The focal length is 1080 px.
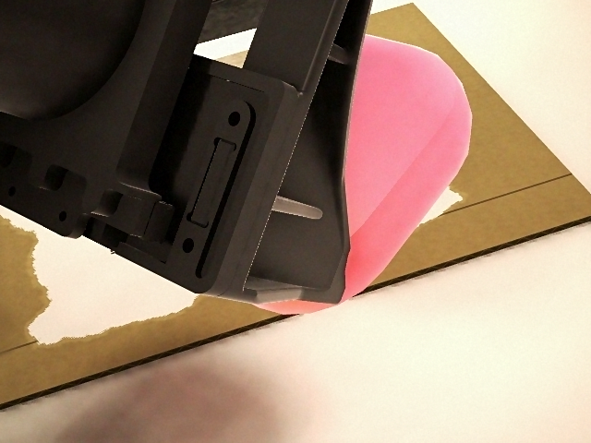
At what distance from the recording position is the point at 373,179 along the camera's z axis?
312 millimetres

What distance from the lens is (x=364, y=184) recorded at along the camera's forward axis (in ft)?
1.02

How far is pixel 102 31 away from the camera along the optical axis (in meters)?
0.23

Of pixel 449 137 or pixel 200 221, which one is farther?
pixel 449 137

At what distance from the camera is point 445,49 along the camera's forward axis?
0.56m

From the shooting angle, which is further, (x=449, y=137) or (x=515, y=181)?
(x=515, y=181)

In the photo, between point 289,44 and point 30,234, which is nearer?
point 289,44

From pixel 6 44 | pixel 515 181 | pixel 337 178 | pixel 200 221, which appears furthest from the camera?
pixel 515 181

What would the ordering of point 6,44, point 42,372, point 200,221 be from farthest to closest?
point 42,372 > point 200,221 > point 6,44

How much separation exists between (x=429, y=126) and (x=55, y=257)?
211mm

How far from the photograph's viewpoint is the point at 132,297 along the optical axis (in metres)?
0.44

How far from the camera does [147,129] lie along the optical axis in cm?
23.6

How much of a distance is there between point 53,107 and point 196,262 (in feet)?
0.16

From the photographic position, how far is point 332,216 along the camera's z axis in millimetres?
294

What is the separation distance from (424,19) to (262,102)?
1.209ft

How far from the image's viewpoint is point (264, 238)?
271 millimetres

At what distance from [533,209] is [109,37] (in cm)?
25.4

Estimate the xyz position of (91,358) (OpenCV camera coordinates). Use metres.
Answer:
(-0.078, 0.053, 0.414)

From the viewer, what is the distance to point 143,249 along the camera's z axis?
0.820 ft

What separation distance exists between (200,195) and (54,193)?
3.7 centimetres

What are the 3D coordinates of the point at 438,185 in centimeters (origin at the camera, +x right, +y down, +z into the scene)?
(4.4, -1.1, 32.9)

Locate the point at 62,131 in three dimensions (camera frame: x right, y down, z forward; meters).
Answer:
(-0.053, -0.020, 0.245)
